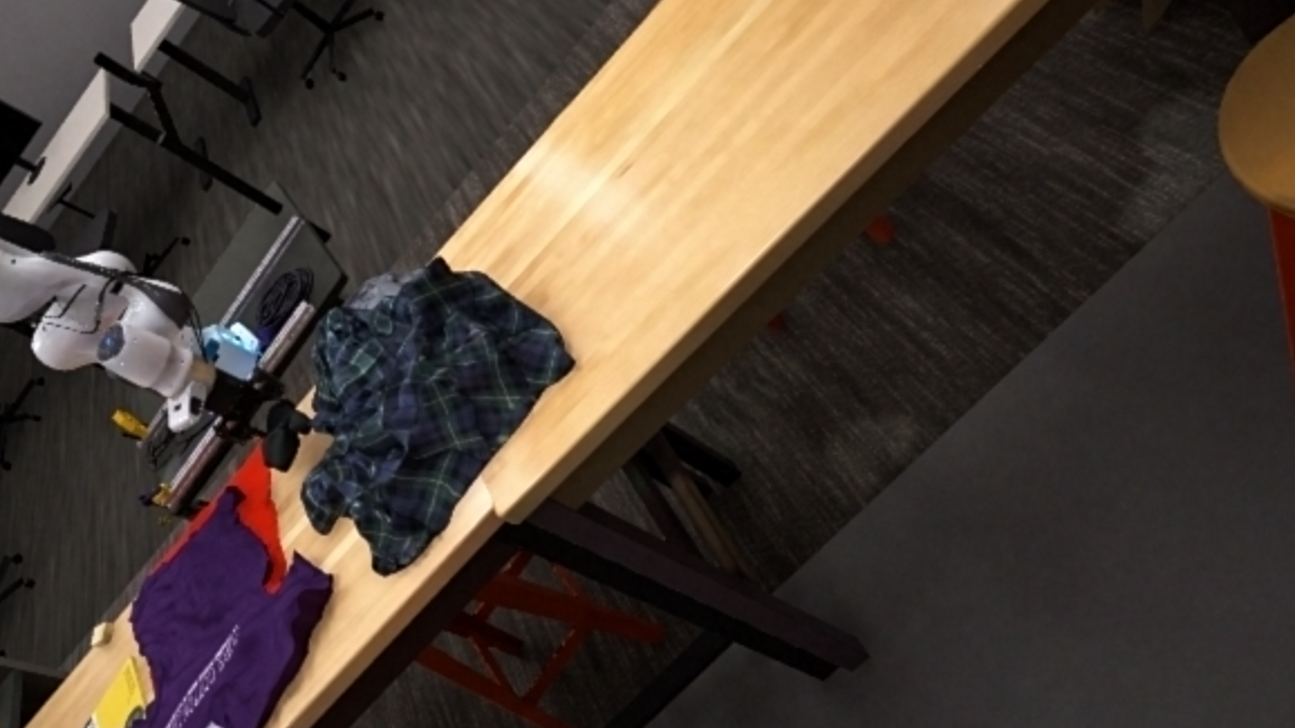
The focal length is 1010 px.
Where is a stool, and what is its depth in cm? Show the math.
Location: (496, 592)
Edge pixels: (504, 707), (577, 584)
Size in pixels = sqrt((577 - 504)^2 + (707 - 584)^2) = 143 px
Physical size ≈ 31.3 cm
Distance from the camera = focal length * physical size / size in pixels = 1010 * 31.3 / 143 = 221.1 cm
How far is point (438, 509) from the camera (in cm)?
148.4
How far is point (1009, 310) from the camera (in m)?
2.087
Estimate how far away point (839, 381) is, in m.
2.306
